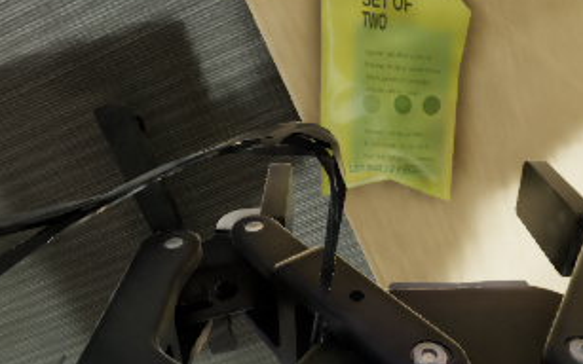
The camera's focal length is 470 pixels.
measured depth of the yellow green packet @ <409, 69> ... 0.189 m
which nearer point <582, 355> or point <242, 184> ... point <582, 355>
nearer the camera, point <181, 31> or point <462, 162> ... point <462, 162>
